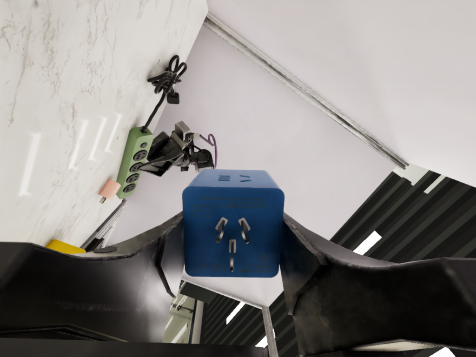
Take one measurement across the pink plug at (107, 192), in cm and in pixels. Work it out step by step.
Actual size ~ 6.0 cm
Edges: (100, 203), (115, 181)
Apparent size = sqrt((115 - 100)**2 + (203 - 181)**2) = 27 px
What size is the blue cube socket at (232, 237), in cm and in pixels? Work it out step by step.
Actual size ~ 7.5 cm
Edges: (232, 277), (233, 169)
Apparent size = sqrt((233 - 232)**2 + (277 - 169)**2) = 108 px
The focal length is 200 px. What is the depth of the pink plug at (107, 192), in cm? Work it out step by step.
Distance = focal length * actual size / apparent size = 200 * 6.0 / 27 = 44.4 cm
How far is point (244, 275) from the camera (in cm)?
13.0
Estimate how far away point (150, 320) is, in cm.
8.6
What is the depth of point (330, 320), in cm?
6.9
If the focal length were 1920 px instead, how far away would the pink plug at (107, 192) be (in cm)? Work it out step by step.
Distance = focal length * actual size / apparent size = 1920 * 6.0 / 27 = 426.7 cm
